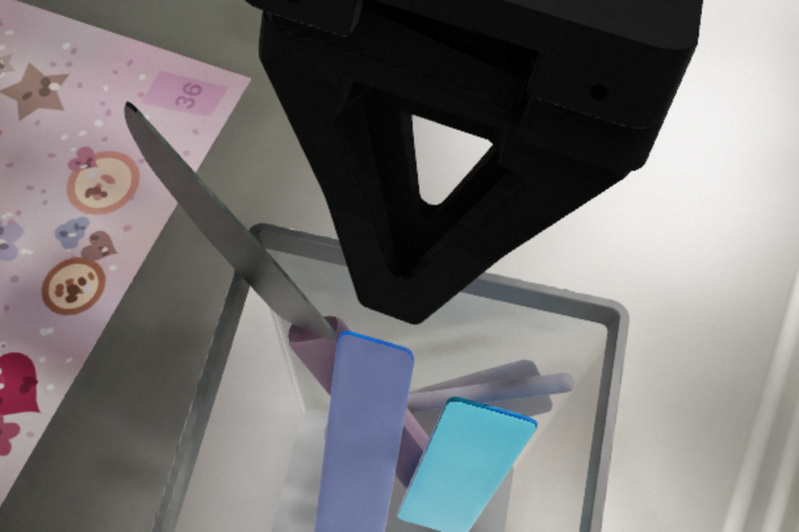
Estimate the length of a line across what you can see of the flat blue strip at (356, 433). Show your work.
Physical size: about 1.9 cm
Endpoints: (326, 430), (400, 439)
Apparent size = sqrt((400 - 326)^2 + (439 - 430)^2) = 75 px
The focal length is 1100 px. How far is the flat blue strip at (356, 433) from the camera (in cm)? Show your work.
Depth = focal length * physical size / apparent size = 1100 * 1.9 / 75 = 27.9 cm
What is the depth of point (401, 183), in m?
0.244
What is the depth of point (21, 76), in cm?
44.5
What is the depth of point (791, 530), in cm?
34.0
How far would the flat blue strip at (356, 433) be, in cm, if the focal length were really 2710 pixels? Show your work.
Depth = focal length * physical size / apparent size = 2710 * 1.9 / 75 = 68.7 cm
